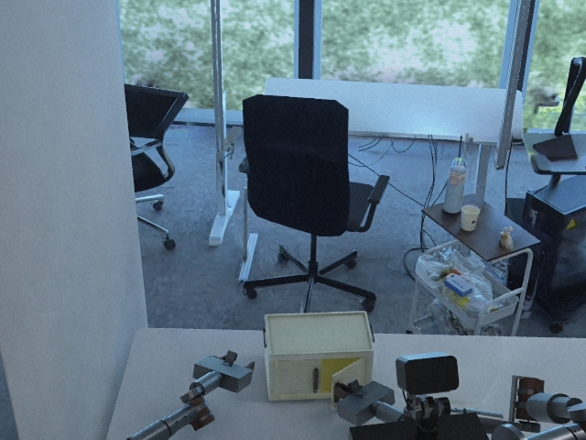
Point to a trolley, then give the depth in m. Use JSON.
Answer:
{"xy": [489, 247], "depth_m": 3.669}

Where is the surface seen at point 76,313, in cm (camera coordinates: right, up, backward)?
(-55.9, -24.0, -234.2)

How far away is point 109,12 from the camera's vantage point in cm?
274.2

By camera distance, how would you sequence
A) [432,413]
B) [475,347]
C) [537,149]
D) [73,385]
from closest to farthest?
[432,413], [73,385], [475,347], [537,149]

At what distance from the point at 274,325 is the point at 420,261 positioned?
4.600ft

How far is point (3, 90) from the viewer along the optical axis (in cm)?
173.2

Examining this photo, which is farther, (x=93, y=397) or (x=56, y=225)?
(x=93, y=397)

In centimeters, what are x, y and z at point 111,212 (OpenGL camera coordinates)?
(-56.0, 2.4, -279.1)

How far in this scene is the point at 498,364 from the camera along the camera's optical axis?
9.461 ft

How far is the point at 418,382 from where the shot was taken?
70.39 inches

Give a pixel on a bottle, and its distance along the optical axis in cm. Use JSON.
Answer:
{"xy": [453, 178], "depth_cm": 378.7}

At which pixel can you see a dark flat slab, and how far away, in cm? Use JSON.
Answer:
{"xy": [558, 150], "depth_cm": 370.4}

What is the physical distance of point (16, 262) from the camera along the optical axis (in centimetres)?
182.0

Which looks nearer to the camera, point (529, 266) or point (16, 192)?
point (16, 192)

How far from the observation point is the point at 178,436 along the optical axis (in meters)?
2.61

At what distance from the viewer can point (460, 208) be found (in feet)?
12.77

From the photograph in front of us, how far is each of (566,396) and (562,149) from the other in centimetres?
171.4

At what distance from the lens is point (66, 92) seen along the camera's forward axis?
2.22m

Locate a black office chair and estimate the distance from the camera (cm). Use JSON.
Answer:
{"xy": [294, 186], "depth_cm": 399.2}

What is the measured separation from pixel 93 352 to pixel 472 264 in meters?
1.97

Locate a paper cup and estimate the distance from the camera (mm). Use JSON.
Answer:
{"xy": [469, 222], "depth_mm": 3741}

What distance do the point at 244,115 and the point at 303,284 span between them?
3.589ft
